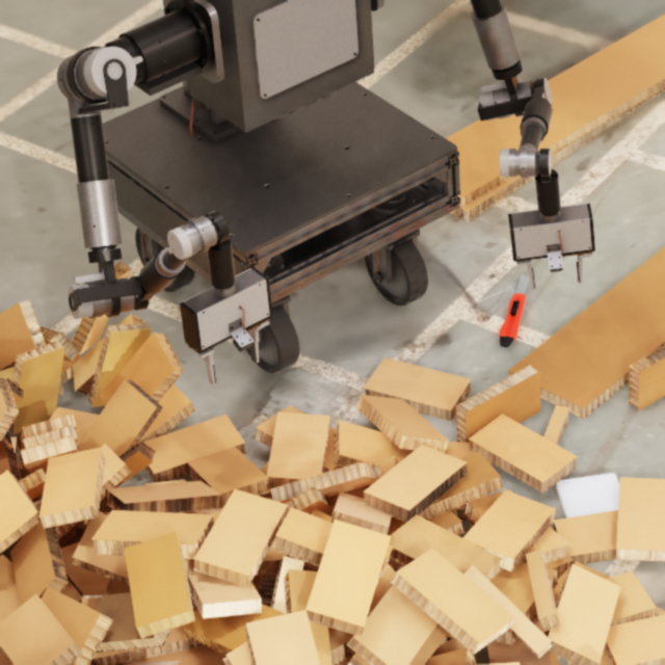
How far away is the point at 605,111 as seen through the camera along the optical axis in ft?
16.69

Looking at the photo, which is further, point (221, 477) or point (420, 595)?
point (221, 477)

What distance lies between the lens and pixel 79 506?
3.94 metres

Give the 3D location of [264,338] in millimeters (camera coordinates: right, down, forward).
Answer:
(-129, 11, 4469)

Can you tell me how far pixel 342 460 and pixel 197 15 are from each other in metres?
0.83

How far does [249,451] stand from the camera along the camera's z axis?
4.36m

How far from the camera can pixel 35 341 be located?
444.5cm

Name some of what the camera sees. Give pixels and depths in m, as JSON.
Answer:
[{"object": "red utility knife", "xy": [514, 311], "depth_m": 4.606}, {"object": "brown cardboard block", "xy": [420, 490], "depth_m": 4.013}]

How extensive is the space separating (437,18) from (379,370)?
52.83 inches

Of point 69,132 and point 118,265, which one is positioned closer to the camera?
point 118,265

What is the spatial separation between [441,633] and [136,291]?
825 millimetres

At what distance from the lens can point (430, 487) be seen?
4.02m

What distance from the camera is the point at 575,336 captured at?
178.10 inches

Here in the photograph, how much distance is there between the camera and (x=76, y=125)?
161.72 inches

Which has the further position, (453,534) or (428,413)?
(428,413)

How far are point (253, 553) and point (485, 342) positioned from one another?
955 mm

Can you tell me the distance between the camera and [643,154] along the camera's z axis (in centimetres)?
504.0

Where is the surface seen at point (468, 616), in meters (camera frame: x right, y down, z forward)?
(0.214, 0.449, 3.723)
